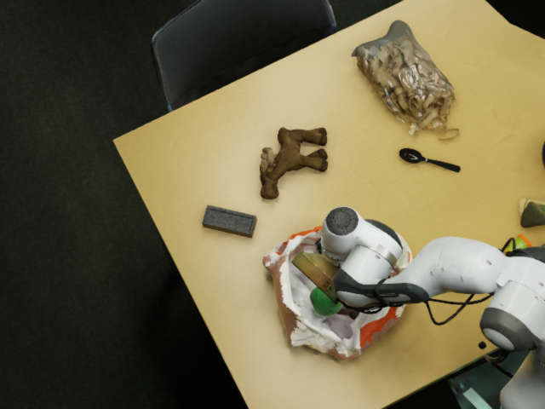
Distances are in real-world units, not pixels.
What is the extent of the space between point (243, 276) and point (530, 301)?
0.88 meters

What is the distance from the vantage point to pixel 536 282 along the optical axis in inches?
94.43

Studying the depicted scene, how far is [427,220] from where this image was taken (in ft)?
10.14

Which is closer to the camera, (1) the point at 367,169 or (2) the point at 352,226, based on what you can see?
(2) the point at 352,226

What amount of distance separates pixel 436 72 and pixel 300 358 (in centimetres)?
78.2

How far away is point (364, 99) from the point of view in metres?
3.21

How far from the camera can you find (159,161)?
3171mm

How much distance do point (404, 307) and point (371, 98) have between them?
56.0 centimetres

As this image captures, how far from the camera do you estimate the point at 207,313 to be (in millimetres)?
3033

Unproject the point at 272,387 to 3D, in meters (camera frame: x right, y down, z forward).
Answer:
(0.001, 0.429, 2.967)

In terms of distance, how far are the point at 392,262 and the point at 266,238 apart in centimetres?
48.6

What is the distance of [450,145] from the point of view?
3.15 metres

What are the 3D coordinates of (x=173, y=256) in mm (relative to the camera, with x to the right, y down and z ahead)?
(-242, 126, 3086)

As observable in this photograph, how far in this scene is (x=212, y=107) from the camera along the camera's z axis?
3215 mm

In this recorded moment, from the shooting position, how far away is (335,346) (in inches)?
115.74

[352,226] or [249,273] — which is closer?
[352,226]

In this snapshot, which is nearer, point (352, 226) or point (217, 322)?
point (352, 226)
